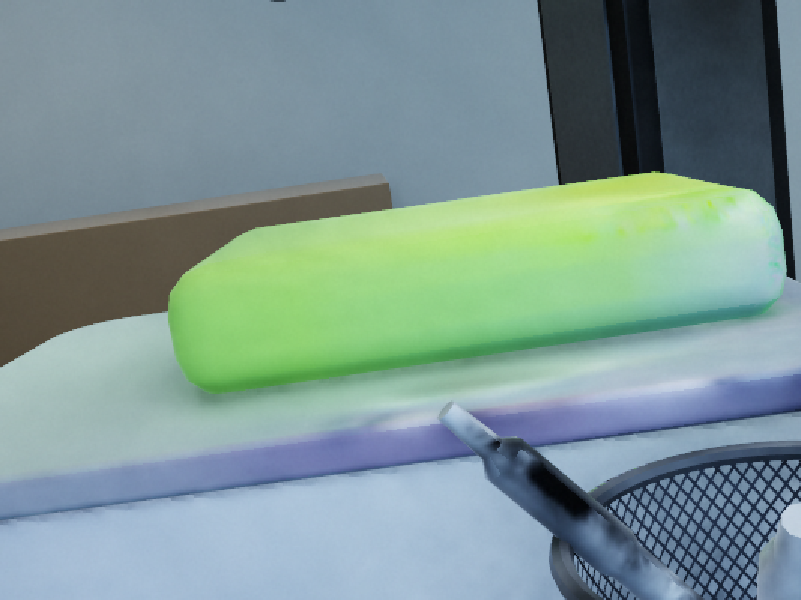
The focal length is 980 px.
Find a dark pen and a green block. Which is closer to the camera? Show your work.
Dark pen: at (537, 486), depth ~ 18.5 cm
Green block: at (645, 239), depth ~ 28.8 cm
Comparison: 18.5 < 28.8
Answer: dark pen
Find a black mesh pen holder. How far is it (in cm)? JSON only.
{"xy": [776, 447], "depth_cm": 22.3}
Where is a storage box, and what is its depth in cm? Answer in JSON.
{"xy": [101, 417], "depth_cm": 29.1}
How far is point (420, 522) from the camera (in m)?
0.252
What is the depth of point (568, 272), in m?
0.288
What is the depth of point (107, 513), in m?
0.251
